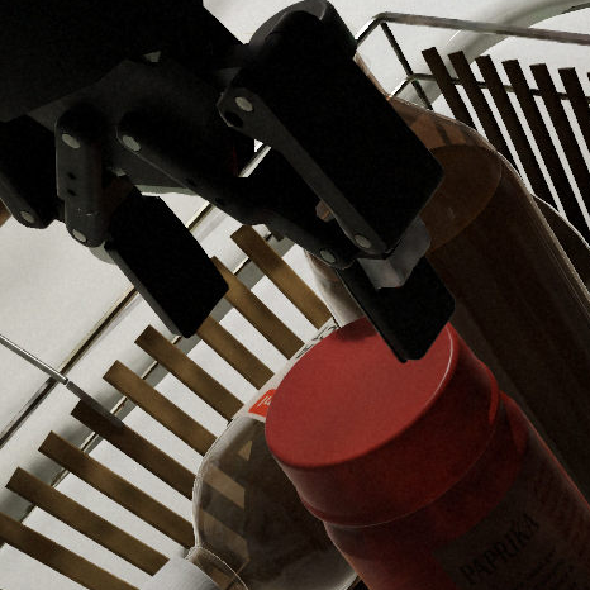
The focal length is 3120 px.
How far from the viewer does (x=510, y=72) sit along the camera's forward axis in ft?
3.374

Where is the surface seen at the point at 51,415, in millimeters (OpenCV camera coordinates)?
(-94, 46, 1201)

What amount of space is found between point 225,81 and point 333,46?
1.16 inches

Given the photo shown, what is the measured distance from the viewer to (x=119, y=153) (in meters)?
0.811

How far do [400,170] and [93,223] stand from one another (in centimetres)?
11.7

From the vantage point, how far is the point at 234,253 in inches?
47.94

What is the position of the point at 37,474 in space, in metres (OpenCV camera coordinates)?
(-0.098, 0.068, 1.189)

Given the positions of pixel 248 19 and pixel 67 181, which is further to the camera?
pixel 248 19

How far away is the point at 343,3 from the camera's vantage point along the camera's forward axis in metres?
1.314

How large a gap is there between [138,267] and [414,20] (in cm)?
23.4

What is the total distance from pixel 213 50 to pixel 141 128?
28 mm

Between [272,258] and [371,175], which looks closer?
[371,175]

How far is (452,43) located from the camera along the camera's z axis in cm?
124.7

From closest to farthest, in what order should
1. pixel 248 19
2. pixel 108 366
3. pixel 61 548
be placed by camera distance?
pixel 61 548
pixel 108 366
pixel 248 19

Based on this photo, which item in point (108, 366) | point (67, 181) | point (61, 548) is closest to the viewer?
point (67, 181)

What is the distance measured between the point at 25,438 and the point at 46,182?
1.136ft

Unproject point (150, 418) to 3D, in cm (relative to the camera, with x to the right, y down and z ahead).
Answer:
(-5.4, 4.6, 116.9)

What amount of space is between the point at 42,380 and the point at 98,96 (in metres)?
0.433

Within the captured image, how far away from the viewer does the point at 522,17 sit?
1.256 meters

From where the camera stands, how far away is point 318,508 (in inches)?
33.58

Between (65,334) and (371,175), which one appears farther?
(65,334)

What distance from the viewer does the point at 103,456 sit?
3.830 ft

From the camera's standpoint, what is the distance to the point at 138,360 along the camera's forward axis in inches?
47.35
